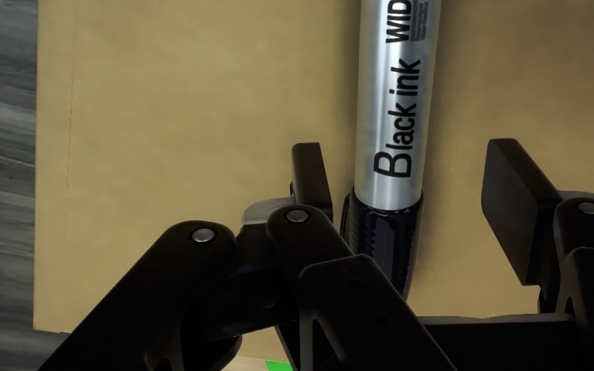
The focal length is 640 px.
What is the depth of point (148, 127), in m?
0.199
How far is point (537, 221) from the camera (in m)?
0.135
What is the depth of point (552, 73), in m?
0.192
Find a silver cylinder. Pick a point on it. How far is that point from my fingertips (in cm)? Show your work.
Where the fingertips would meet: at (399, 170), depth: about 17.3 cm
Silver cylinder: at (396, 184), depth: about 18.7 cm
Ahead = object depth - fingertip depth = 18.7 - 17.3 = 1.4 cm
Right of the fingertips: about 0.1 cm
Down from the fingertips: about 0.4 cm
Straight-line distance = sqrt(ahead^2 + right^2 + down^2) = sqrt(1.4^2 + 0.1^2 + 0.4^2) = 1.5 cm
